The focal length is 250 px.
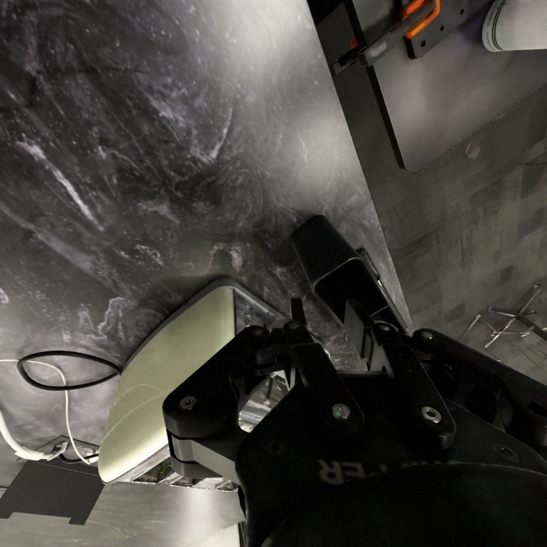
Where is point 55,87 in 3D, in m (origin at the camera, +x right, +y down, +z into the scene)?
(-0.190, -0.161, 0.214)

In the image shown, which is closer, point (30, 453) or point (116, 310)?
point (116, 310)

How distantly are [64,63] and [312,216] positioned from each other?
27.7cm

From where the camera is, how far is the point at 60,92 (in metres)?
0.22

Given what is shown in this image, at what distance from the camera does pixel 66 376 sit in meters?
0.41

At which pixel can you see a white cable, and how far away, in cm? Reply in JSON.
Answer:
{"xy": [18, 451], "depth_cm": 43.3}

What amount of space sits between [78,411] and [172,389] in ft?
1.15

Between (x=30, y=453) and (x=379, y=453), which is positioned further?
(x=30, y=453)

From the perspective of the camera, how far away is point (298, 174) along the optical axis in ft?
0.97

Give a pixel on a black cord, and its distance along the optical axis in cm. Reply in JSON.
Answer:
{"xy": [30, 380], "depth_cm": 37.8}

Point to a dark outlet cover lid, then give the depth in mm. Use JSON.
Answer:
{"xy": [59, 501], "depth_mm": 547}

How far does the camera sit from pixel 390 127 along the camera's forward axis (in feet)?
1.21

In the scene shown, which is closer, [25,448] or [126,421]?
[126,421]

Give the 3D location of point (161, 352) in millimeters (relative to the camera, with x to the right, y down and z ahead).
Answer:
(-145, 103, 318)

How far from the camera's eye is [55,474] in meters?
0.55

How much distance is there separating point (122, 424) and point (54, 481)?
1.589 ft

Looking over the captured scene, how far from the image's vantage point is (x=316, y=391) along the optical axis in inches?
3.05

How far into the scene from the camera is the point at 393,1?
288 mm

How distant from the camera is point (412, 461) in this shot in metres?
0.06

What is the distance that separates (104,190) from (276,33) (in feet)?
0.75
